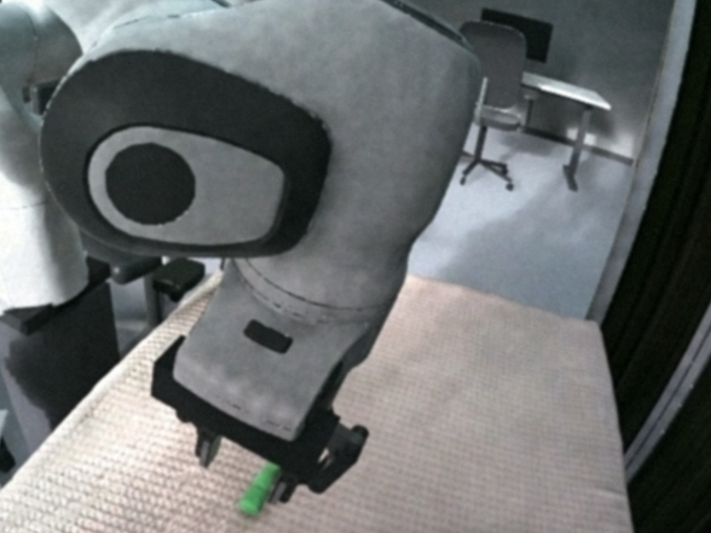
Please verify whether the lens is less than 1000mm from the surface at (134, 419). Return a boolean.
True
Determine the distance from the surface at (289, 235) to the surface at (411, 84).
They're about 73mm apart.
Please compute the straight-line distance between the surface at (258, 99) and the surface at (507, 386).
I get 556mm.
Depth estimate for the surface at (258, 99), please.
175mm, roughly.
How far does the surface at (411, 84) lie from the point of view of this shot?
Close to 186mm.
